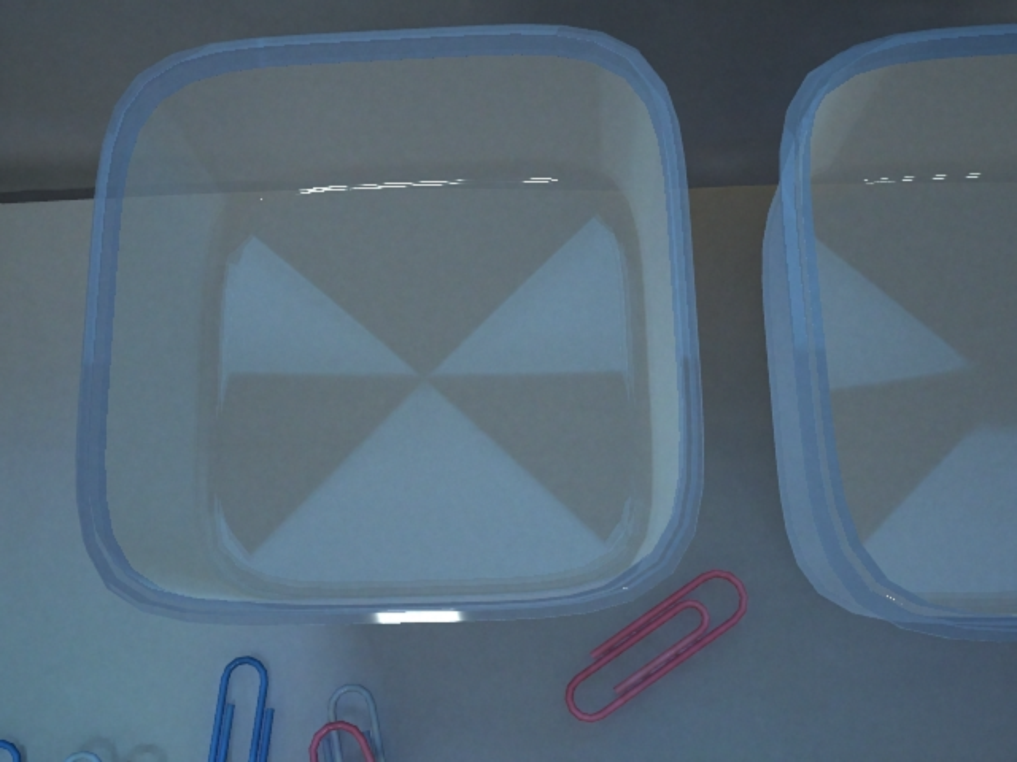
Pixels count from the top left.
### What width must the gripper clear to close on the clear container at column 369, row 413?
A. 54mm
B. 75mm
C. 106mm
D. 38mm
B. 75mm

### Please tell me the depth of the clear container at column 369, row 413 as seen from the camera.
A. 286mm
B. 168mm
B. 168mm

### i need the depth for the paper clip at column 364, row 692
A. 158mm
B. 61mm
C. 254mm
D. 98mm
A. 158mm

